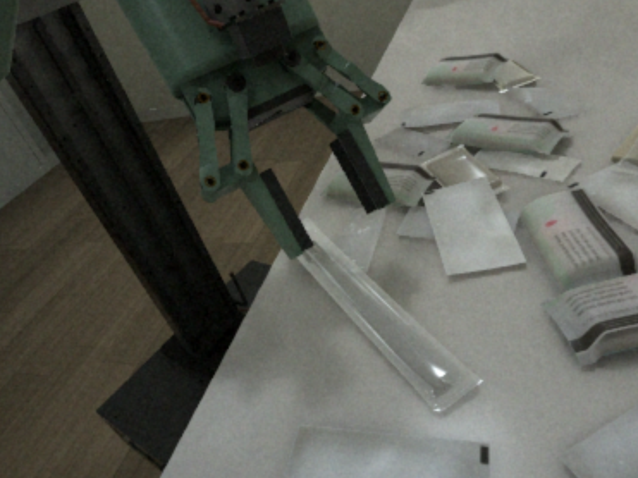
Prompt: Tell me the distance between the camera and the spot at pixel (527, 196). (in centimeters) A rough figure will do.
Response: 35

Prompt: How far does the camera sit from the clear wrapped toothbrush seen at (434, 367) (centimeters)? A rough figure will do.
Response: 25

Prompt: Find the real distance, not the image one, between the spot at pixel (611, 93) and the clear wrapped toothbrush seen at (434, 367). (in centimeters) A rough figure will do.
Response: 34

Prompt: Find the depth of the spot at pixel (361, 361). (in centimeters) A rough figure will do.
Response: 27

Prompt: which is deeper the spot at pixel (2, 466) or the spot at pixel (97, 306)
Response: spot at pixel (97, 306)

Prompt: depth of the spot at pixel (611, 93)
(in centimeters) A rough figure will do.
Response: 44

Prompt: How far does the spot at pixel (368, 183) lie from the point of view of this shot (centimeters)? A rough figure will do.
Response: 28

